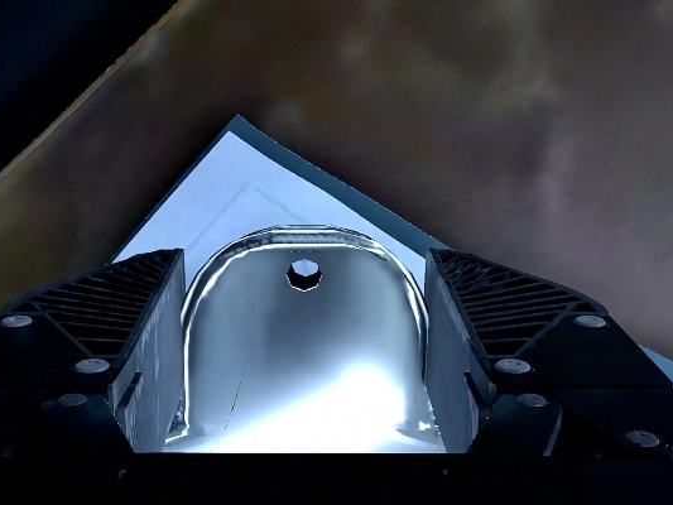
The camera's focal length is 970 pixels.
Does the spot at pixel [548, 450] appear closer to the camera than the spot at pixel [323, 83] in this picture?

yes

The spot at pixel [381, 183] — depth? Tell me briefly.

27.4 cm, roughly.

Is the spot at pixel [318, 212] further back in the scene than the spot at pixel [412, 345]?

yes

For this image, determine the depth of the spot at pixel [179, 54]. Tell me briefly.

Depth: 26.8 cm.

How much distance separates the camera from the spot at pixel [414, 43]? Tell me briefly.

The camera is 27.6 cm from the spot at pixel [414, 43].

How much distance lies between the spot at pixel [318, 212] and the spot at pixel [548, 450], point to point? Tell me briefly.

Just about 15.6 cm.

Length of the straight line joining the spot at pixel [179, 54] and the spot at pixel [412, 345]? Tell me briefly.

12.3 cm

